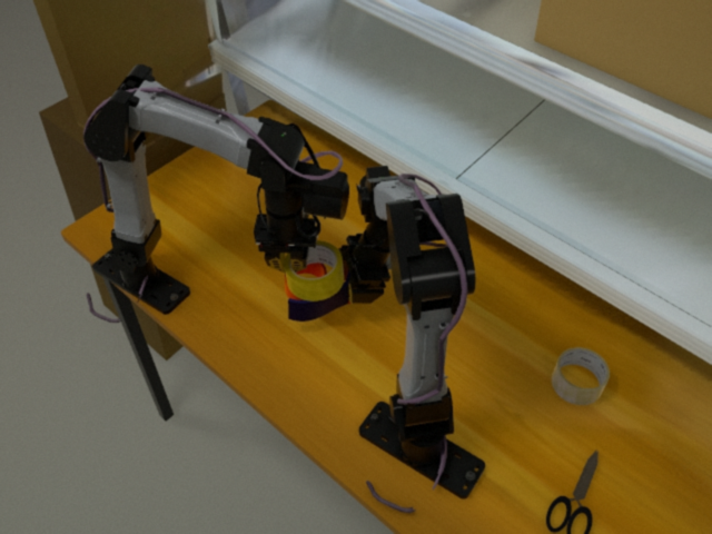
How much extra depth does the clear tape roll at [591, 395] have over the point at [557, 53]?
15.2 cm
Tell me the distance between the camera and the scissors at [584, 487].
108.2 cm
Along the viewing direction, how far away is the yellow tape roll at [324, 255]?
123.9 cm
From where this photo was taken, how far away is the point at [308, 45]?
161.2 cm
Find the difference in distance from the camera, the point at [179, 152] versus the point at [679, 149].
82.1 cm
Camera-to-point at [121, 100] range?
97.1 cm
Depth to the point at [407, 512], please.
105.0 cm
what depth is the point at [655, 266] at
118.4 cm
